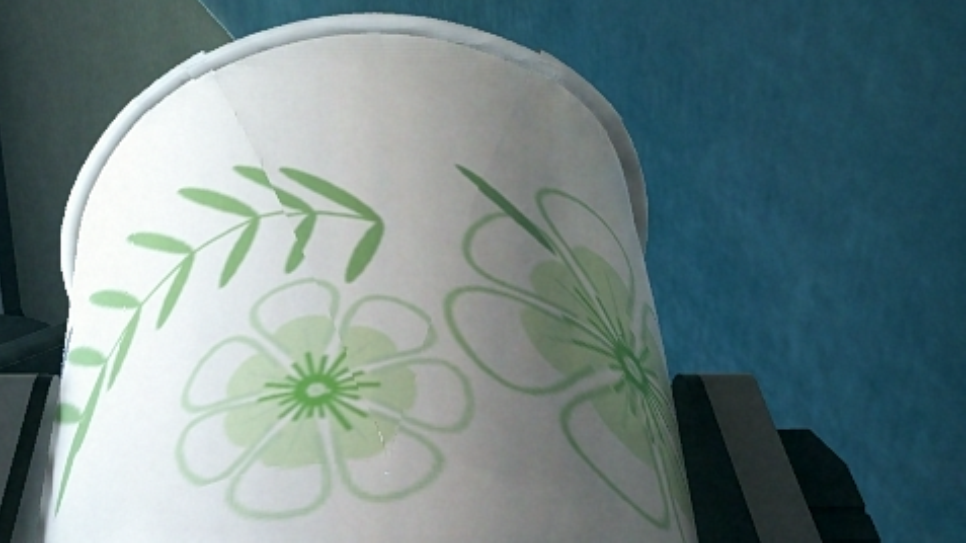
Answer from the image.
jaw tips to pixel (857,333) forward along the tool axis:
174 mm
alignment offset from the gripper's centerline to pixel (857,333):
right: 121 mm, down: 115 mm
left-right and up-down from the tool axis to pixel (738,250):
right: 104 mm, down: 119 mm
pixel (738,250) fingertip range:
268 mm
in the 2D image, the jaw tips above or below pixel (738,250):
below
